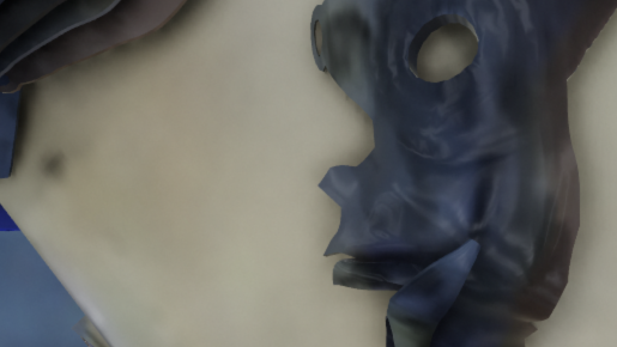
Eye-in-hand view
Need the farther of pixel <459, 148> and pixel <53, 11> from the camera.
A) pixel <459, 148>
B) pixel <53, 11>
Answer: B)
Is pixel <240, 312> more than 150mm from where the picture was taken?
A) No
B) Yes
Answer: B)
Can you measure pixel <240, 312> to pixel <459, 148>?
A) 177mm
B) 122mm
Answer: B)
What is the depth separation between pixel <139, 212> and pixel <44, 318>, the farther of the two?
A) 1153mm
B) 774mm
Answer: A)
